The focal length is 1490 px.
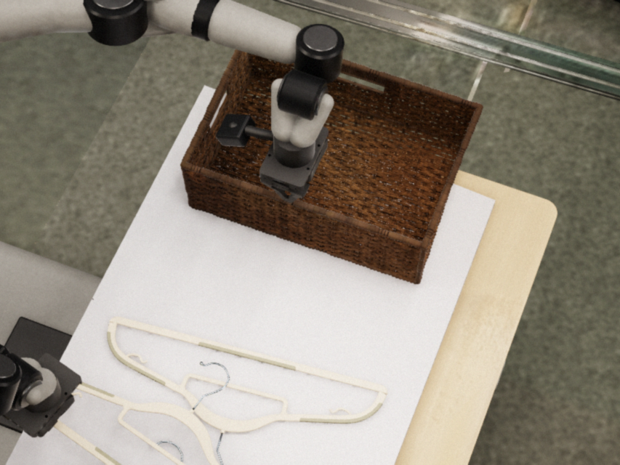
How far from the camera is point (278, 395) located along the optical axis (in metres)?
2.153

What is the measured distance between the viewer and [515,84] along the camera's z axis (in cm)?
318.4

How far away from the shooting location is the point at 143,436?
206.5 centimetres

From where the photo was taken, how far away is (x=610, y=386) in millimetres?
2857

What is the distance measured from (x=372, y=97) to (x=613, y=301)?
2.825 ft

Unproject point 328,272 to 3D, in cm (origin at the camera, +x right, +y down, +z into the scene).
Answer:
(2.8, 6.0, 224.8)

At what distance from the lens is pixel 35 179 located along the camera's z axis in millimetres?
3064

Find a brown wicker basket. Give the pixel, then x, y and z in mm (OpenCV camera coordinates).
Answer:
[268, 219], at (-62, -19, 2241)

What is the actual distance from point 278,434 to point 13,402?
1.383 ft

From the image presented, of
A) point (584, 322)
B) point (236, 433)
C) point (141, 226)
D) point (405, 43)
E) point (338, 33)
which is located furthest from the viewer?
point (405, 43)

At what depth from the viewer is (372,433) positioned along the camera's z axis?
212.6 centimetres

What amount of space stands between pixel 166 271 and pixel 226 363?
177 millimetres

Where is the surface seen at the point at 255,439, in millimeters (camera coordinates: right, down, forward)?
(-77, 294, 2121)

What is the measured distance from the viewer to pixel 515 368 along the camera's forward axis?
2874 millimetres

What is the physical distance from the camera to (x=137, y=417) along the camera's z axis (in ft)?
7.004

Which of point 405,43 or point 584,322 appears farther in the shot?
point 405,43

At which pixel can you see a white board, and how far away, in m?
(356, 314), 2.214 m

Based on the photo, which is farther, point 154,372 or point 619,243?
point 619,243

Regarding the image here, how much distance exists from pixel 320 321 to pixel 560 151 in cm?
107.3
